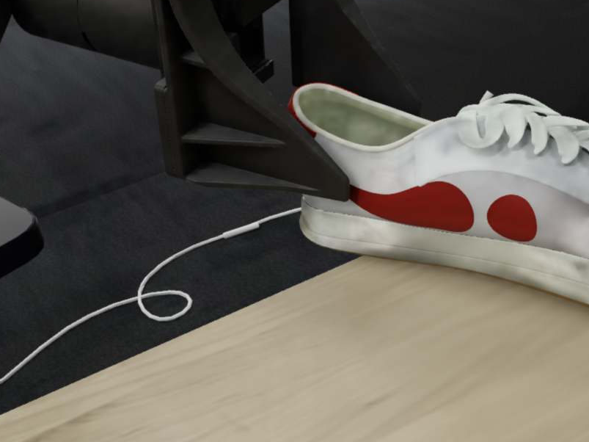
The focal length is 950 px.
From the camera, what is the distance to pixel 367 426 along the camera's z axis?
35.6 cm

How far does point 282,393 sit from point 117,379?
0.245 feet

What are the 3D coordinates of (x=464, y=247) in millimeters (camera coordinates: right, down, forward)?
(75, 11, 418)

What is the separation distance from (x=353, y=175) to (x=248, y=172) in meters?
0.05

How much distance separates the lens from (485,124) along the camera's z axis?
0.39 meters

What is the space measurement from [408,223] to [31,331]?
5.616 feet

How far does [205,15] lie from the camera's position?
40.3 cm

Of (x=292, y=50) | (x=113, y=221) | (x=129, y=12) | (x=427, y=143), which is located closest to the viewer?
(x=427, y=143)

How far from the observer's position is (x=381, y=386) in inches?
14.69

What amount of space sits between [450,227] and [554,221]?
0.164ft

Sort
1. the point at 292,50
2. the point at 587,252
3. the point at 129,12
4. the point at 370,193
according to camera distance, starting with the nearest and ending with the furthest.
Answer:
1. the point at 587,252
2. the point at 370,193
3. the point at 129,12
4. the point at 292,50

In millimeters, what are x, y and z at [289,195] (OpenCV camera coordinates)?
(-12, -62, 2320)

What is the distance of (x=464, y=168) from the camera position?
393 mm

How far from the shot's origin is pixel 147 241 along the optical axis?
224.6 centimetres

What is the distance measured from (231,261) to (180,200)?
34.6 centimetres

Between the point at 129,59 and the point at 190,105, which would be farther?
the point at 129,59

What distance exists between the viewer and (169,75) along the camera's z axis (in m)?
0.41

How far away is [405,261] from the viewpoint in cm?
44.1

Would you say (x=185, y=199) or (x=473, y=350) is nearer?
(x=473, y=350)

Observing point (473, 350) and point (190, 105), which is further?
point (190, 105)

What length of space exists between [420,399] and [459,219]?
8.4 centimetres

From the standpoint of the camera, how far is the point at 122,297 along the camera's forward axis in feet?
6.76

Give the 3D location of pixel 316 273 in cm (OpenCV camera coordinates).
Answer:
(4.7, 11.1, 201.6)
